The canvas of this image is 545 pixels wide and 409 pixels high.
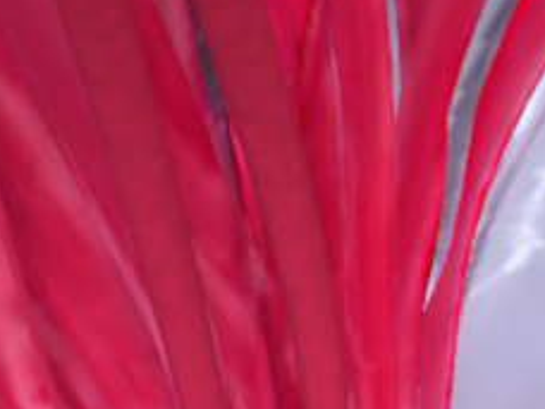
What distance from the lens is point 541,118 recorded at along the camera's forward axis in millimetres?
176

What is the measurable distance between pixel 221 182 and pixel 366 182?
0.021m

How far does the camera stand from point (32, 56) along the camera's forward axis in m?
0.145

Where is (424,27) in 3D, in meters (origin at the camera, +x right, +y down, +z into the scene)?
(0.019, -0.023, 0.160)

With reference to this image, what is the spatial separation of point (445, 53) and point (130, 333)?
0.062m

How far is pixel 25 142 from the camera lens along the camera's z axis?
5.90 inches

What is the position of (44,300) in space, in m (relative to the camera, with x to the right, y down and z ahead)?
(-0.032, 0.013, 0.176)

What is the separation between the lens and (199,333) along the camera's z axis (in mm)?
172

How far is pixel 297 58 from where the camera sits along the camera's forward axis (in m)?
0.154

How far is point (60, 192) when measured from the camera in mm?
158

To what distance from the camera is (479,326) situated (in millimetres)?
215

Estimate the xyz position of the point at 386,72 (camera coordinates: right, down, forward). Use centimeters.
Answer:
(1.4, -1.6, 15.7)

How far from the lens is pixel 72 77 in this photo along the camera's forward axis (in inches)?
5.84

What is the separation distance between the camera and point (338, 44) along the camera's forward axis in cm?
15.3
